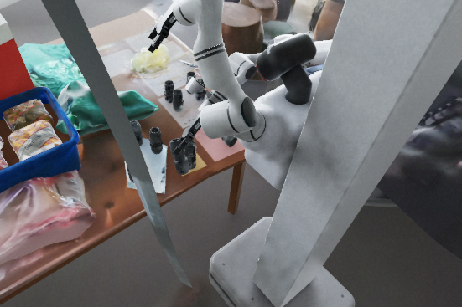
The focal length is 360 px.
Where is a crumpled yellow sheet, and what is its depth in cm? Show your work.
Pixel: (140, 64)
Edge pixels: (131, 58), (168, 58)
Size in the image = 168 − 131 = 37 px
Real size ≈ 17.3 cm
Depth = focal length × real size ÷ size in the image = 360 × 17.3 ÷ 37 = 168.3 cm
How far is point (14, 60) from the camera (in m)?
1.28
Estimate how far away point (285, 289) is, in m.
1.27
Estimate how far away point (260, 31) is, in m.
2.64
